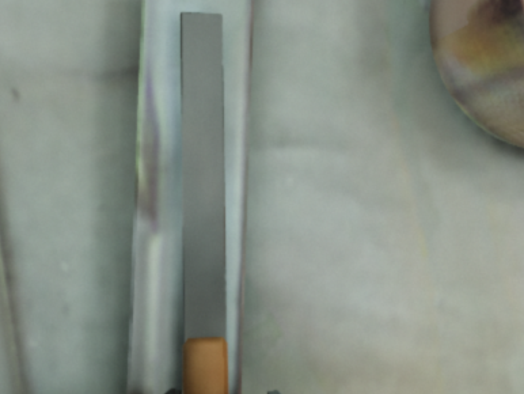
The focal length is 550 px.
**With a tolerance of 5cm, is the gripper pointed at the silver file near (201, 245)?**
yep

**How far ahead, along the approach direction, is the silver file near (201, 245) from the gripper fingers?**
2.9cm

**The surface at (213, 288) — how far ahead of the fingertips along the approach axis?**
2.2cm

